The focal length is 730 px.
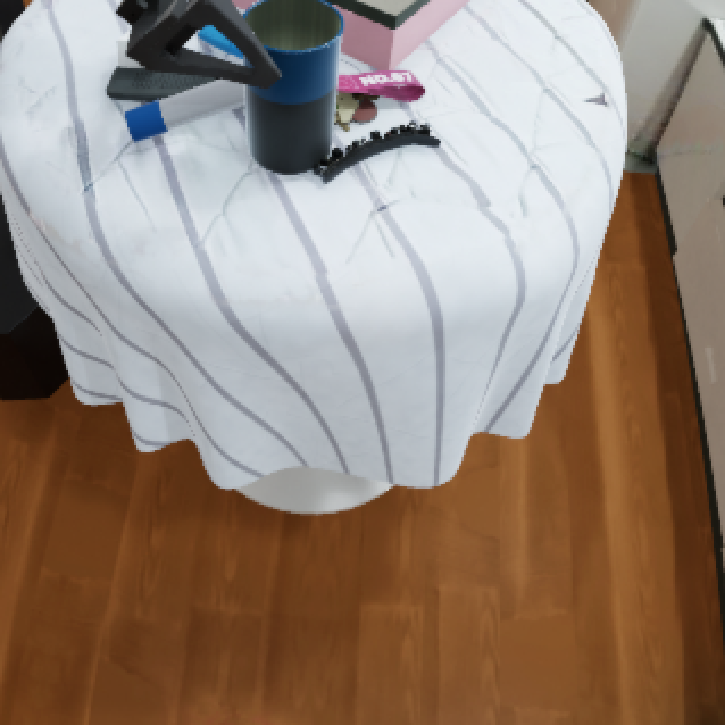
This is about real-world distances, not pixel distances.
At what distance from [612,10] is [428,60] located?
0.98 meters

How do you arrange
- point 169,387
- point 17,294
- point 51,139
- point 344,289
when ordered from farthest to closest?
1. point 17,294
2. point 169,387
3. point 51,139
4. point 344,289

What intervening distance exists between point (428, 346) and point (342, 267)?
87mm

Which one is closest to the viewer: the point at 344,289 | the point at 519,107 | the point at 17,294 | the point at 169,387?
the point at 344,289

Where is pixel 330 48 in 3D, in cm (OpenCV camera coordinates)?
(-2.3, -19.4, 42.4)

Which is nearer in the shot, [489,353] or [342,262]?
[342,262]

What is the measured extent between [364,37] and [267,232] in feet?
0.68

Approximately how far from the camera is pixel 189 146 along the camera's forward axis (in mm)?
522

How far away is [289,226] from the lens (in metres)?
0.49

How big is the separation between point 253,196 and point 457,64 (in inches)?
9.35

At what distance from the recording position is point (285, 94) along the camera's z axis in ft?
1.45

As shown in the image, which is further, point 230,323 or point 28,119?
point 28,119

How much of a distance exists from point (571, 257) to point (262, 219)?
0.23 meters

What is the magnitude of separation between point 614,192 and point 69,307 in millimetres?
467

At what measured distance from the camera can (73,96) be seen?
21.28 inches

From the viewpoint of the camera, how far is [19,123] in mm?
519

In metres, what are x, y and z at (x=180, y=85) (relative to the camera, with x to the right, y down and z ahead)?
(-0.148, -0.211, 0.532)

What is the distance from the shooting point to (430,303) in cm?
48.4

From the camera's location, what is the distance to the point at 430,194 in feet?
1.69

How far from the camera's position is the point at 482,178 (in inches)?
20.54

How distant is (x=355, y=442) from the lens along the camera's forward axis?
2.089ft

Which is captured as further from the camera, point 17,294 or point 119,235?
point 17,294

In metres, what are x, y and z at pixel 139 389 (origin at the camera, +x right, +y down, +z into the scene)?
(-0.190, 0.029, 0.608)
